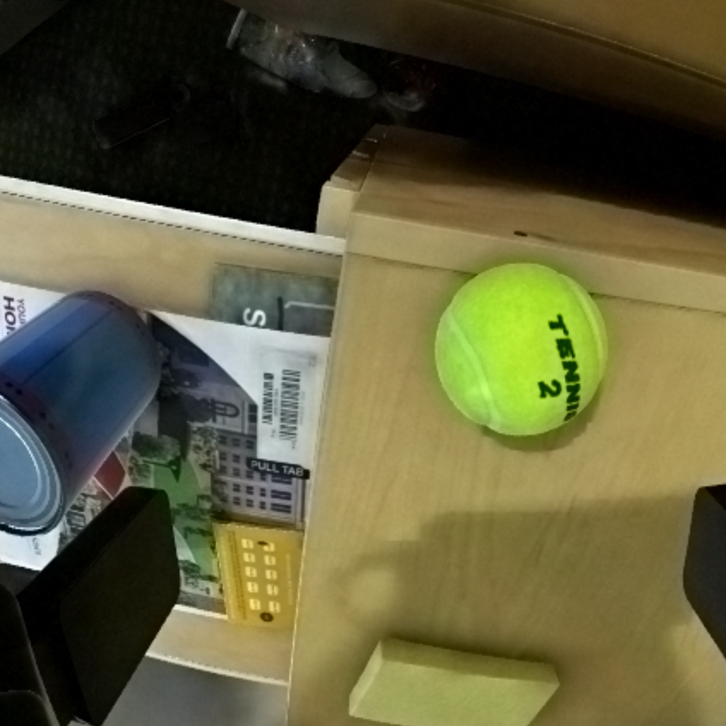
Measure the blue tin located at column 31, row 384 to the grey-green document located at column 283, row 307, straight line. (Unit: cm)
Close to 12.8 centimetres.
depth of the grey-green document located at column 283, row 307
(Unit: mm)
It's roughly 307 millimetres from the lens.
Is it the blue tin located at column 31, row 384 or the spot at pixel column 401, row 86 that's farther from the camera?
I'd go with the spot at pixel column 401, row 86.
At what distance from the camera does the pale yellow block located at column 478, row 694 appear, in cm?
Approximately 35.0 centimetres.
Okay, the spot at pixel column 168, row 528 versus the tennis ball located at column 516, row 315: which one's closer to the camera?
the spot at pixel column 168, row 528
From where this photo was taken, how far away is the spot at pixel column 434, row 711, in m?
The camera is 0.359 metres from the spot at pixel column 434, row 711.
